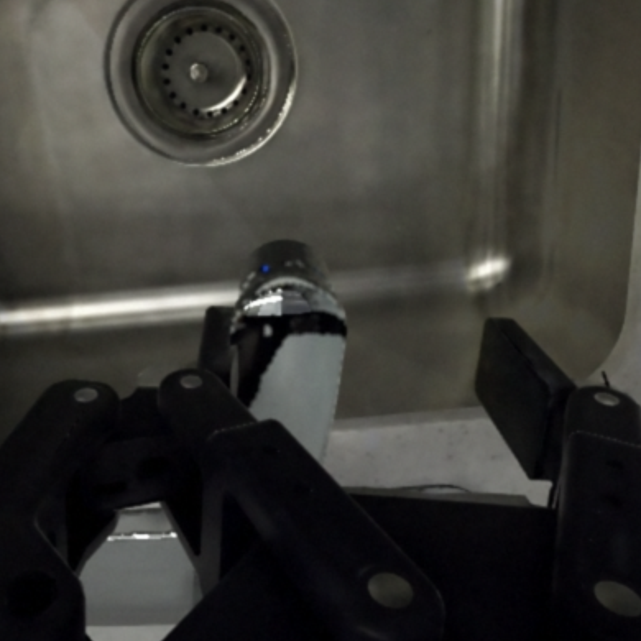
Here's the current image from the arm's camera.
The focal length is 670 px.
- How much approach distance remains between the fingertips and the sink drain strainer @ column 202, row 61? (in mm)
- Around 294 mm to go.
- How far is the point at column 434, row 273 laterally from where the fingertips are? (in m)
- Looks like 0.101 m right.
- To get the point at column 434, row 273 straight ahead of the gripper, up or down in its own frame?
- You'd move down.
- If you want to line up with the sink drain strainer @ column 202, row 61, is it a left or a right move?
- Left.
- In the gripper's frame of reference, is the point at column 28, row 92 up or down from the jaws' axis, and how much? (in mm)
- Move the gripper 39 mm up.
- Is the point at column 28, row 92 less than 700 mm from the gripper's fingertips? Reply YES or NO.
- YES
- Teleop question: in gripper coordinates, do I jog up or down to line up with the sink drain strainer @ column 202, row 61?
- It's up.
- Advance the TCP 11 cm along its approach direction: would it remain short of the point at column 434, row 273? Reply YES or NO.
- YES
